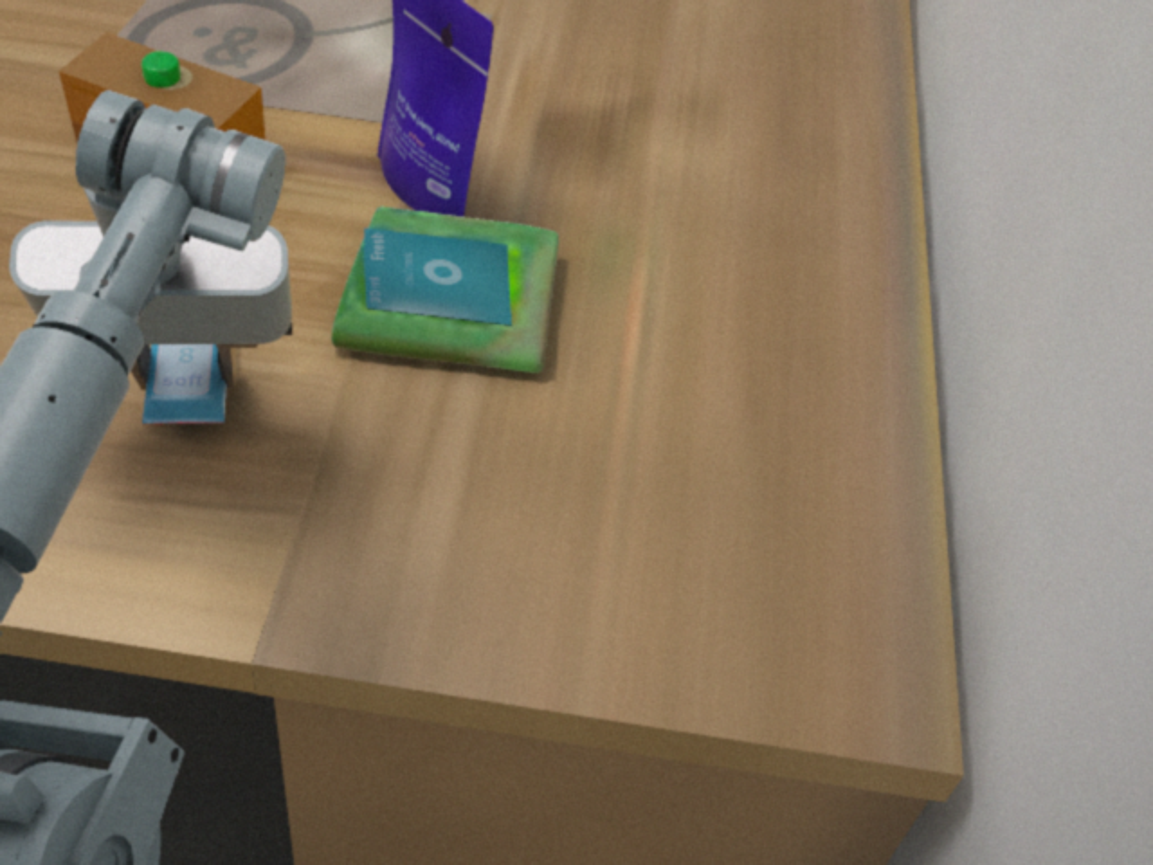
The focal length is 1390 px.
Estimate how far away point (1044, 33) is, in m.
1.004
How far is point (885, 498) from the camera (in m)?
1.017
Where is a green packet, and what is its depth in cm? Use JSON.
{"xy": [373, 337], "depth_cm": 103.6}
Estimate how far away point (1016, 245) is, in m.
0.988
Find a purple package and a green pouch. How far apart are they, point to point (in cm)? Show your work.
Purple package: at (445, 98), depth ≈ 109.6 cm
Green pouch: at (458, 289), depth ≈ 106.3 cm
Offset in the image plane ≈ 15.4 cm
Depth offset = 109.6 - 106.3 = 3.3 cm
Total distance = √(offset in the image plane² + depth offset²) = √(15.4² + 3.3²) = 15.7 cm
